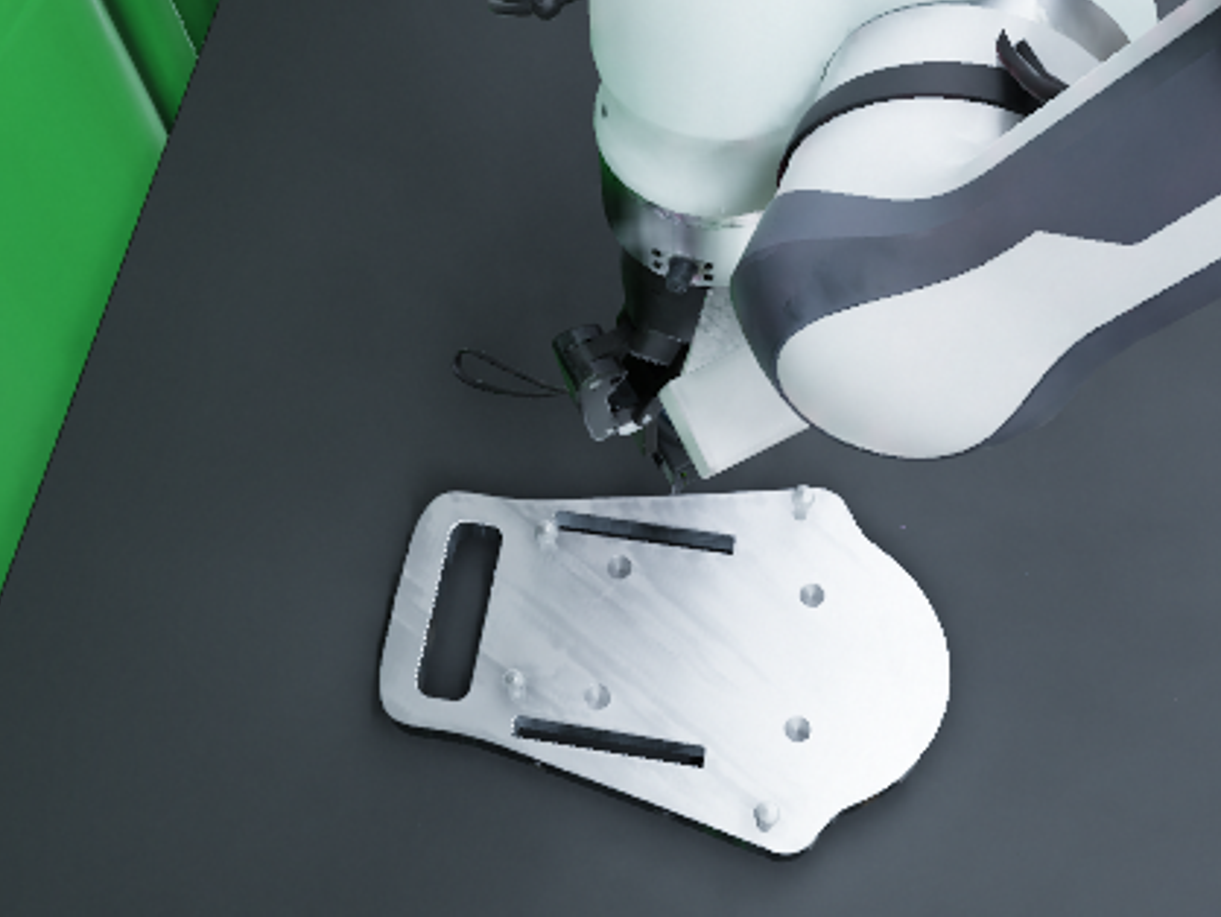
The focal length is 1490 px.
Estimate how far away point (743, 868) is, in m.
0.71
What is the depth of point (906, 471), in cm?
80.7
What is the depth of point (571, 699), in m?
0.74
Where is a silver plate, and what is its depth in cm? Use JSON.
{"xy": [766, 699], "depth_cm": 73.2}
